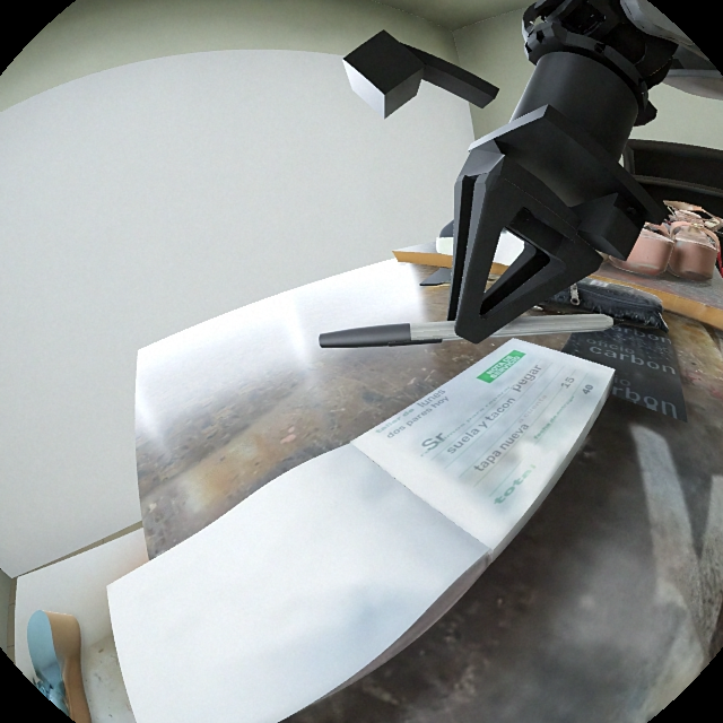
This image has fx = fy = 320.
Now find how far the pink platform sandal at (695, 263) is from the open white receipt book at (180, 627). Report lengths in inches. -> Approximately 24.7 in.
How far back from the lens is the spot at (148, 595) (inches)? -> Approximately 3.8 in.
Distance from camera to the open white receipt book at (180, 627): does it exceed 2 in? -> Yes.
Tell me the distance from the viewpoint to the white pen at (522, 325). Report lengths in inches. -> Approximately 6.0 in.
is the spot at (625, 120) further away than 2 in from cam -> Yes.
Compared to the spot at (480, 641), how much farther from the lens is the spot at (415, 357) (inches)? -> Approximately 7.6 in.
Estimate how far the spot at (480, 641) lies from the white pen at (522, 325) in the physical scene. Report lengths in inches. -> Approximately 5.7 in.
